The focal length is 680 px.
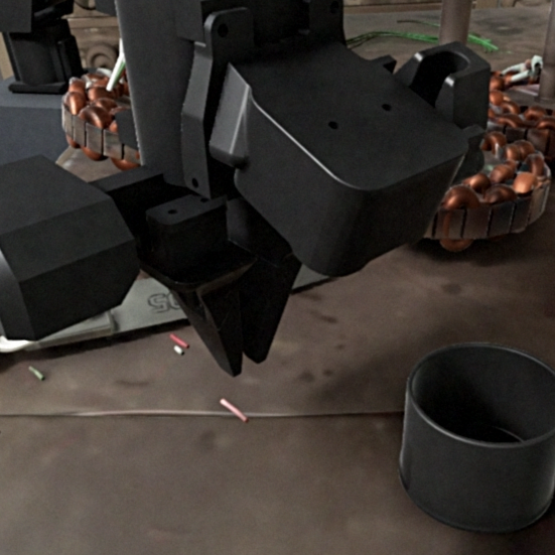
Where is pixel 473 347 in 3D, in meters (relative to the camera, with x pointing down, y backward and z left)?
(0.027, -0.263, -0.077)

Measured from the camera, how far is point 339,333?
0.354m

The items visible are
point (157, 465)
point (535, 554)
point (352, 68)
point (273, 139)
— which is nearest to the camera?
point (273, 139)

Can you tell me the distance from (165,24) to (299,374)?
7.12 inches

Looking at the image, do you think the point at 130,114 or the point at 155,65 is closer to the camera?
the point at 155,65

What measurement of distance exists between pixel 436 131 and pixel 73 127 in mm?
373

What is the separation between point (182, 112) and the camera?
0.197 m

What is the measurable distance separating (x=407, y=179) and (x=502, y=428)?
0.495 ft

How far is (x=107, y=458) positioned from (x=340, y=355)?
0.123 metres

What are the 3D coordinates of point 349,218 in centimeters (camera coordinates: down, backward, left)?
(-1.4, -17.0, -1.8)

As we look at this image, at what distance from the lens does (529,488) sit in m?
0.227

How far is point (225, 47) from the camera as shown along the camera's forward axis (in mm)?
187

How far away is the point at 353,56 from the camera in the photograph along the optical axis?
8.04 inches

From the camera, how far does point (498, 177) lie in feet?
1.293

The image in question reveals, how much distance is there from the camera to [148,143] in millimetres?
219

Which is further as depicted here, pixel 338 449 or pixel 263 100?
pixel 338 449

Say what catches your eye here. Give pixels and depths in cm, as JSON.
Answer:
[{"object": "dark grey container", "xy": [506, 472], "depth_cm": 22.0}]

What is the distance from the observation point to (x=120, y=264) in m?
0.190
